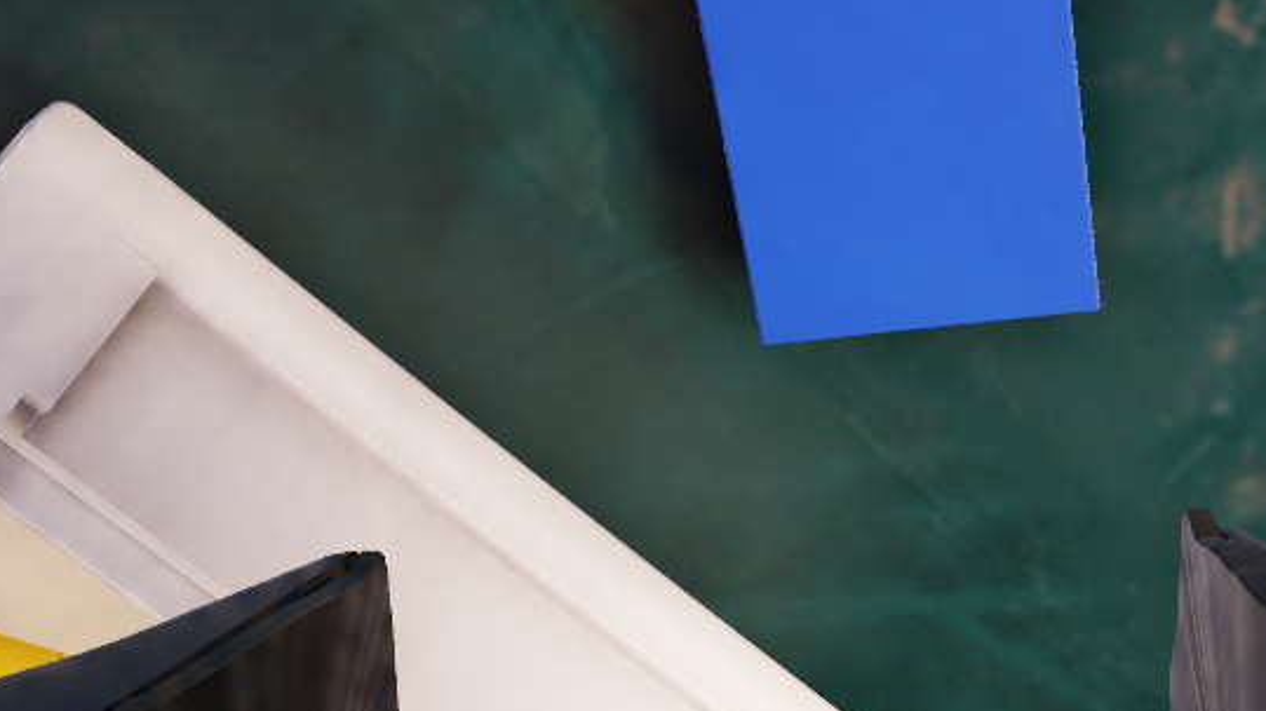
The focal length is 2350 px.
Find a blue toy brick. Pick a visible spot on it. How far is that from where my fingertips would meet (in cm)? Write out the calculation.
Where the fingertips would meet: at (784, 646), depth ≈ 15.1 cm
Blue toy brick: at (886, 130), depth ≈ 20.8 cm
Ahead = object depth − fingertip depth = 20.8 − 15.1 = 5.7 cm
Right of the fingertips ≈ 0.6 cm
Down from the fingertips ≈ -3.8 cm
Distance = √(ahead² + right² + down²) = √(5.7² + 0.6² + (-3.8)²) = 6.9 cm
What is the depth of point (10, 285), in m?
0.187
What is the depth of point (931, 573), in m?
0.255
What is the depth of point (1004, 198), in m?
0.211
